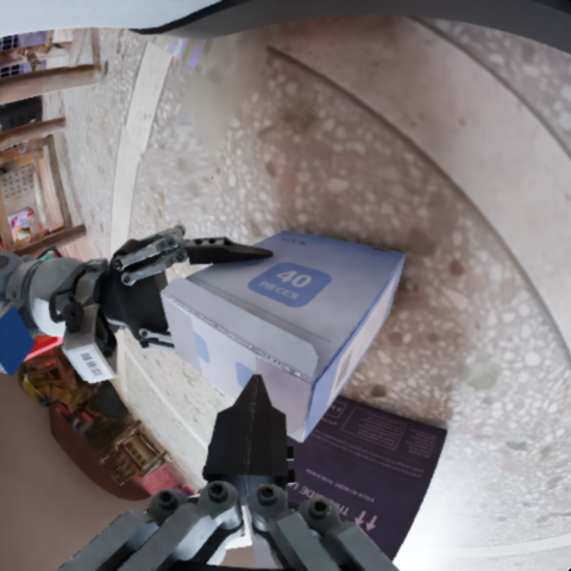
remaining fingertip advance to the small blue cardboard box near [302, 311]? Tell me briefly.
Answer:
30 millimeters along the approach axis.
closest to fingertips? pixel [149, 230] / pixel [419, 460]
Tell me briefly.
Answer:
Pixel [419, 460] sits closer.
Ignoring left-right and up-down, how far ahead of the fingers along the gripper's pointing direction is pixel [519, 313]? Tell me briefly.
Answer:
34 millimeters forward.
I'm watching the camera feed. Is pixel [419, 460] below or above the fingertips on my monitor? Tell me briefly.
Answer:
In the photo, pixel [419, 460] is below the fingertips.
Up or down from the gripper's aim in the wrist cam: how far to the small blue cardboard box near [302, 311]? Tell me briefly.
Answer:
Move 20 millimeters up.
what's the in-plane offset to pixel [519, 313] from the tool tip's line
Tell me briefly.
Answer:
Adjust 192 millimeters right and 11 millimeters up.
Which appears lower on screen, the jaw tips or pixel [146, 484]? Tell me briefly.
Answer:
In the photo, pixel [146, 484] appears lower than the jaw tips.
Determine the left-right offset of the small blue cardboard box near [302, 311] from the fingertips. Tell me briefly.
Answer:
About 23 millimeters right, I think.
